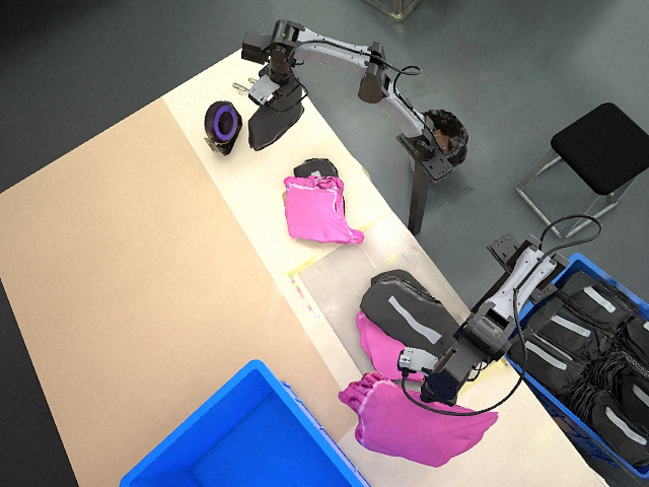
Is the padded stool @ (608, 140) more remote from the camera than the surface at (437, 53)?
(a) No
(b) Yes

(a) No

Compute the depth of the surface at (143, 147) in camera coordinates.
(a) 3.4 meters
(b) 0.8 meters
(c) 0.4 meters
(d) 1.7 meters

(d) 1.7 meters

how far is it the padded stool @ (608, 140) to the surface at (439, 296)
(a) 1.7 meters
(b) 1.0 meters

(b) 1.0 meters

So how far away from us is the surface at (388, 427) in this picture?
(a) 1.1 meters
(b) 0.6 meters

(a) 1.1 meters

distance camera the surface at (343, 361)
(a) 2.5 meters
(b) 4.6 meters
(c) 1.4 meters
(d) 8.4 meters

(c) 1.4 meters

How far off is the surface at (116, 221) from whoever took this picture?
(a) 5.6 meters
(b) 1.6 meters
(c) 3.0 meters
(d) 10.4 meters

(b) 1.6 meters

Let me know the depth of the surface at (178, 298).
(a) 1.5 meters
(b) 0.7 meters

(a) 1.5 meters

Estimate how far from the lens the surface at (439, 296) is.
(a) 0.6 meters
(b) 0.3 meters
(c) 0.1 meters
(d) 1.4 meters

(d) 1.4 meters

